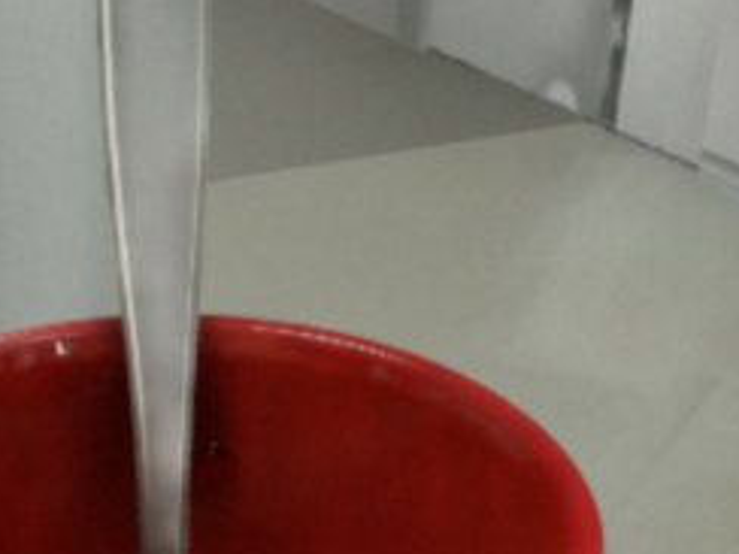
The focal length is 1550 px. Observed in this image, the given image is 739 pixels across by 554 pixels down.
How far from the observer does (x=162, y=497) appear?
0.187m

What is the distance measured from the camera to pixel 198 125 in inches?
7.87

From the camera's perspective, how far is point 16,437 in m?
0.192

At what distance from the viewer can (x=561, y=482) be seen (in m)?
0.166

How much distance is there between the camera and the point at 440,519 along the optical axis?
0.626 feet

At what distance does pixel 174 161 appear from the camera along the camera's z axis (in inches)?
7.79

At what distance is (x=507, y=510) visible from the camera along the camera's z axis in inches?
7.01

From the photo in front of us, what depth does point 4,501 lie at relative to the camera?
0.638ft
